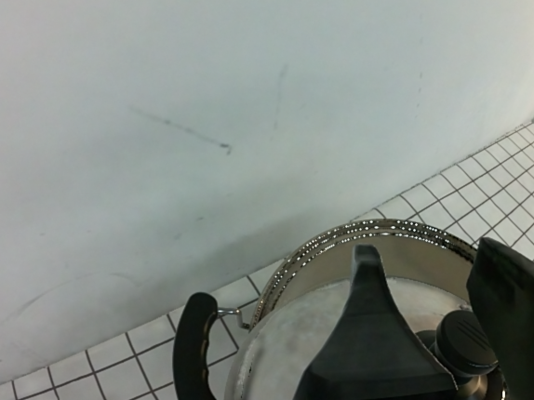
Q1. How far does the TCP still need to travel forward to reach the level of the point at (402, 18)? Use inches. Roughly is fine.
A1. Looks like 7 inches.

Q2. On which side, left or right, of the fingers is the point at (280, 53)?
A2. Easy: left.

Q3. Euclidean distance, fingertips → the point at (181, 185)? Use inches. Roughly is fine.
A3. It measures 7 inches.

Q4. Quick check: fingertips to the point at (280, 53), along the approach axis, how far? Use inches. Roughly is fine.
A4. Close to 5 inches.

